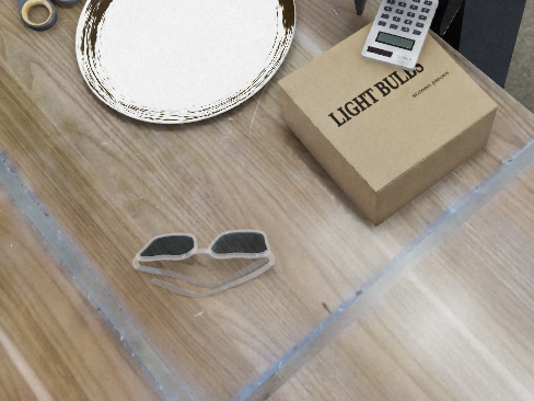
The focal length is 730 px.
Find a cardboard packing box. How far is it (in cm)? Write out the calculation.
Location: (405, 123)
Edge pixels: (338, 42), (441, 179)
Apparent span = sqrt((441 - 338)**2 + (179 - 42)**2) = 171 px
Real span ~ 17.2 cm
Depth = focal length * real span / apparent span = 730 * 17.2 / 171 = 73.4 cm
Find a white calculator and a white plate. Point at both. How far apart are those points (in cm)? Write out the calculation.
White calculator: at (397, 29), depth ~ 73.2 cm
White plate: at (189, 2), depth ~ 88.5 cm
Gap in the image plane ~ 24.1 cm
Depth gap = 88.5 - 73.2 = 15.3 cm
Total distance = sqrt(gap in the image plane**2 + depth gap**2) = sqrt(24.1**2 + 15.3**2) = 28.5 cm
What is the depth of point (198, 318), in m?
0.726
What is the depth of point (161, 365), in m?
0.710
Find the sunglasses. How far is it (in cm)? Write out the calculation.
Location: (174, 247)
Edge pixels: (134, 267), (274, 260)
Apparent span = sqrt((274 - 134)**2 + (267 - 260)**2) = 140 px
Real span ~ 14.5 cm
Depth = focal length * real span / apparent span = 730 * 14.5 / 140 = 75.6 cm
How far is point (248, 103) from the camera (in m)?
0.822
